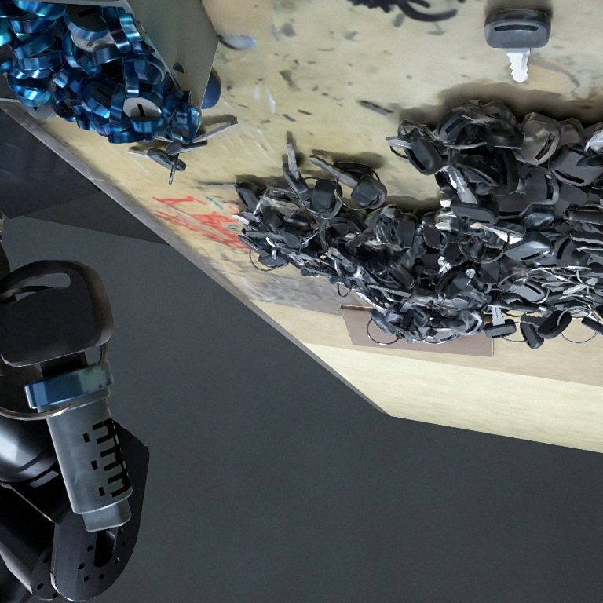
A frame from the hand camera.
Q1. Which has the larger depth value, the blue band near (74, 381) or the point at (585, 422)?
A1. The point at (585, 422).

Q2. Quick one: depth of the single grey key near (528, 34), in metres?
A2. 0.283 m.

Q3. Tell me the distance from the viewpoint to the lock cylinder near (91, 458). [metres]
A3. 0.144 m.

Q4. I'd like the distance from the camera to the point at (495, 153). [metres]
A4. 0.354 m.

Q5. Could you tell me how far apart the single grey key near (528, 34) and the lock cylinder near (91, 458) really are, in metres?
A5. 0.235 m.

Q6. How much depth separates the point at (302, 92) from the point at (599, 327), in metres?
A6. 0.130 m.

